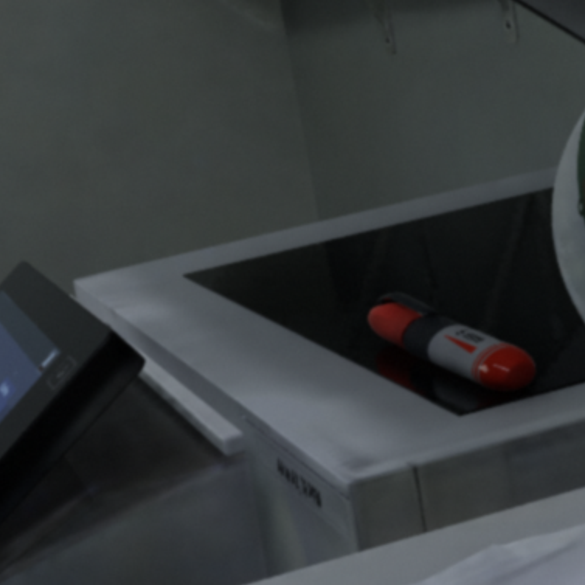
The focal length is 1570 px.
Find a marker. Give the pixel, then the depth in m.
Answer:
[458,357], 0.601 m

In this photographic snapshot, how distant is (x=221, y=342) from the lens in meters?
0.76

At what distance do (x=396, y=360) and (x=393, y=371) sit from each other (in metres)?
0.02

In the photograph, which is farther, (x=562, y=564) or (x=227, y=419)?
(x=227, y=419)

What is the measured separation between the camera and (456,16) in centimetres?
191.2

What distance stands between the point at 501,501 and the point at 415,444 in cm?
3.5

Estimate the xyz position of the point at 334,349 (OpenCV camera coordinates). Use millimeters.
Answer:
(18, 25, 697)

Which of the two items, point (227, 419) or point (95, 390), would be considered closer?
point (95, 390)

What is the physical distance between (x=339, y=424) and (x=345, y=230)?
461 mm

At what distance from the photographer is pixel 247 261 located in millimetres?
978

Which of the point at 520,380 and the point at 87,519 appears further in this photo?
the point at 87,519

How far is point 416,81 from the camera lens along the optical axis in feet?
6.83

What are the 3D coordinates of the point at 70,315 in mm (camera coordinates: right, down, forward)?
(-98, 10, 693)

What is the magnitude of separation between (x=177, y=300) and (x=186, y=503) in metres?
0.27

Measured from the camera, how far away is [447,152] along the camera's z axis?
2.03 m

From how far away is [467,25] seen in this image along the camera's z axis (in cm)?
188.7

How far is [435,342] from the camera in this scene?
0.62m

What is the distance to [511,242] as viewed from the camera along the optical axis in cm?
87.3
